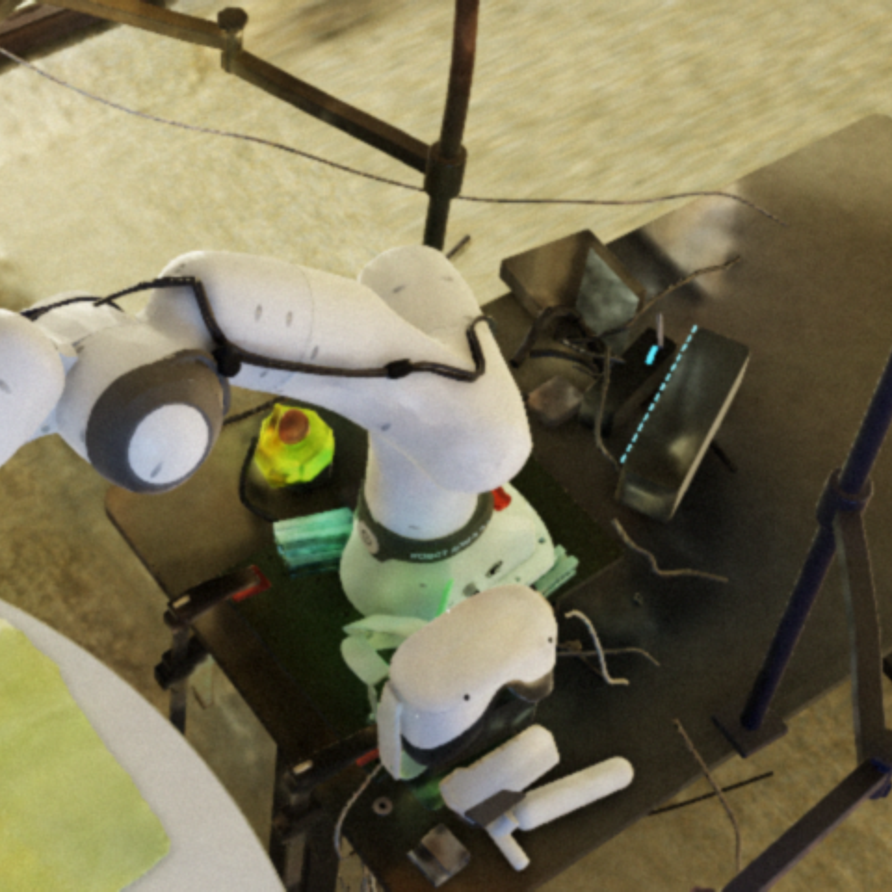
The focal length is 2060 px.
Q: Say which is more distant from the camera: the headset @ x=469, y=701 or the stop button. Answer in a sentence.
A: The more distant is the stop button.
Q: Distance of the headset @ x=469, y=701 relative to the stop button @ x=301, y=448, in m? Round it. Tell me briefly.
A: Somewhere around 0.4 meters.
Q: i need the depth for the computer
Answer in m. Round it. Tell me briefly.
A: Approximately 2.2 meters.
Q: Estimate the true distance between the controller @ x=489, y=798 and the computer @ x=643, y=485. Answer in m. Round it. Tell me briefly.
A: roughly 0.4 meters
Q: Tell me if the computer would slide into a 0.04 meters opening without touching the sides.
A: no
